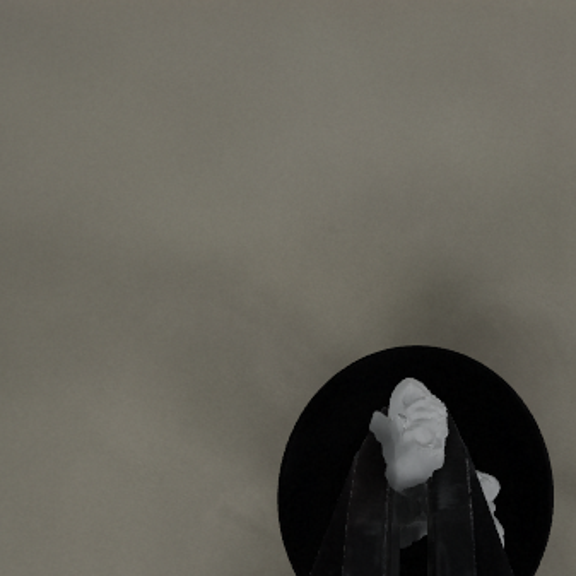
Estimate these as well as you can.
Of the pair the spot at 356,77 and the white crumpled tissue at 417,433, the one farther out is the spot at 356,77.
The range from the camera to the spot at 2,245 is 388mm.
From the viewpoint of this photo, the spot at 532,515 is 175mm away.
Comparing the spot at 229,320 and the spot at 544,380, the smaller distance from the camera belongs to the spot at 544,380.
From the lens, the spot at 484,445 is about 231mm away.
